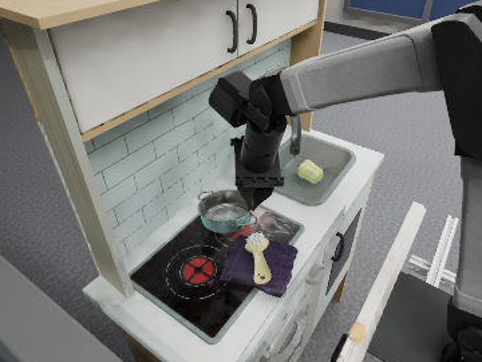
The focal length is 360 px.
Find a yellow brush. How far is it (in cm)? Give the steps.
Position in the image: (261, 242)
Edge pixels: (256, 233), (260, 285)
Apparent size = √((260 − 256)² + (285 − 233)²) = 52 px
True size ≈ 8.9 cm
Distance from the camera = focal length × true size ÷ apparent size = 360 × 8.9 ÷ 52 = 61.6 cm
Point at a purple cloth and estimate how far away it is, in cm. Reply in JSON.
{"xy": [238, 266], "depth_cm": 59.9}
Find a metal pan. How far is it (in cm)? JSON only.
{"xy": [232, 207], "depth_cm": 68.9}
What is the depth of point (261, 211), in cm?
72.3
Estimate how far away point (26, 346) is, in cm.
27.4
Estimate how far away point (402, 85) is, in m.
0.34
